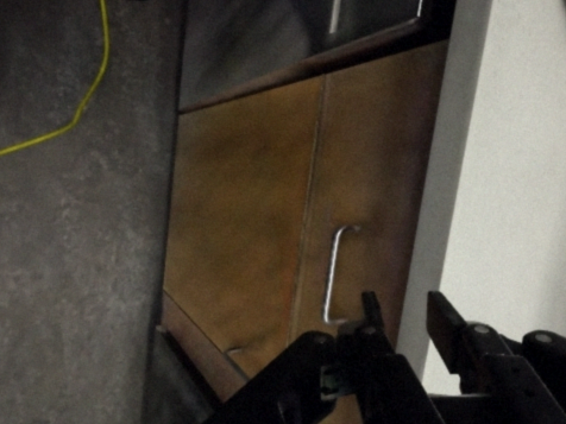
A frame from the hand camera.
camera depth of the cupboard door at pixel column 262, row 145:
53.0 centimetres
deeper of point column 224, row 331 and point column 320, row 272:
point column 224, row 331
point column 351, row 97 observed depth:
37.4 centimetres
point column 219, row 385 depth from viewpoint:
59.9 centimetres
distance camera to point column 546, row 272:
39.4 centimetres
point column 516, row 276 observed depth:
33.5 centimetres
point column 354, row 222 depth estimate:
35.3 centimetres
